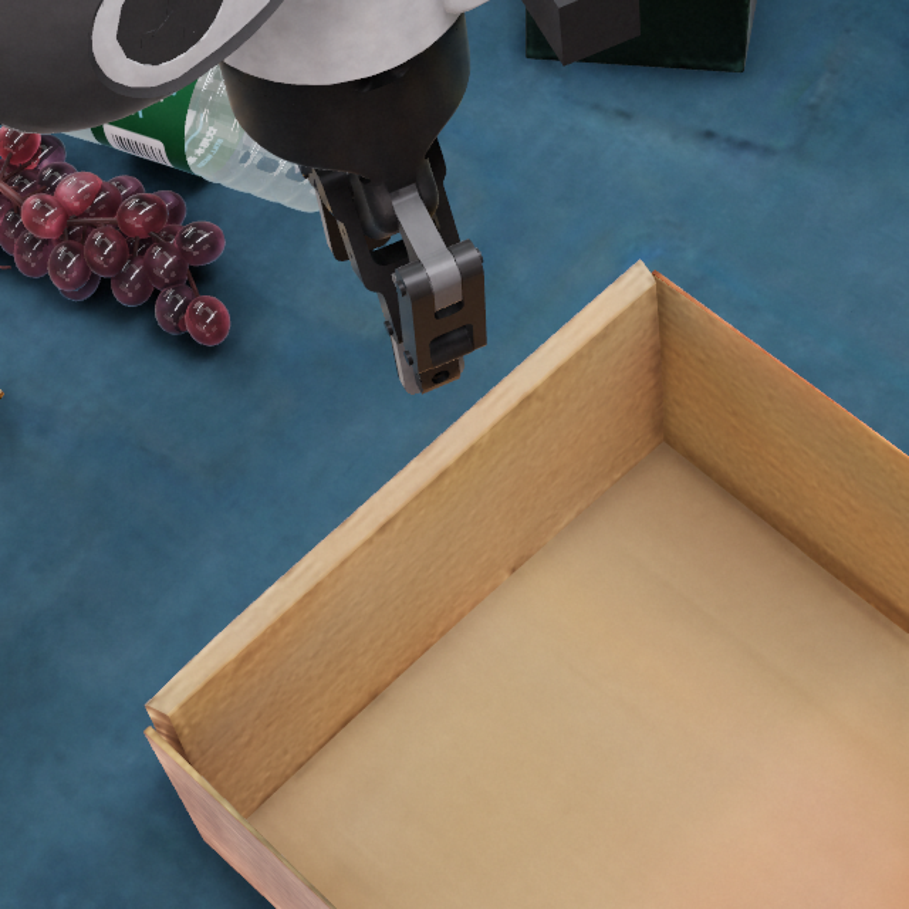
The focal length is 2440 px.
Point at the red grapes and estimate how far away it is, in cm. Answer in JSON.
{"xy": [107, 229], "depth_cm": 105.0}
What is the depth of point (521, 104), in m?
1.110
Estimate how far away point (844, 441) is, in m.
0.901
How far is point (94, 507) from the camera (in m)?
1.017
